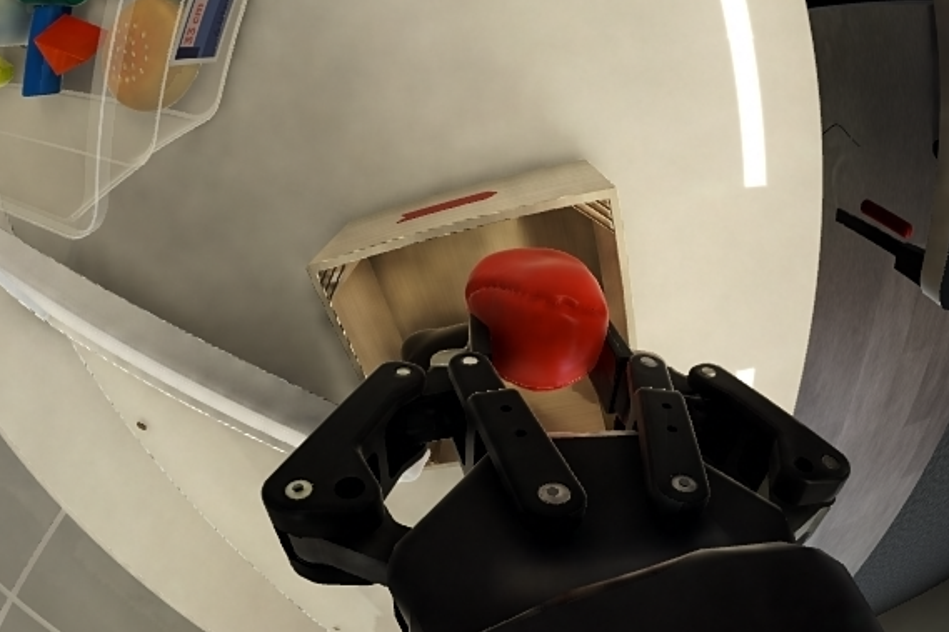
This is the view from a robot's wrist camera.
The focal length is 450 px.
> sideways and vertical correction to aim the gripper at the toy red block near column 62, row 55 in cm? Return JSON. Count right and up as positive.
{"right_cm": -25.3, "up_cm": 15.8}
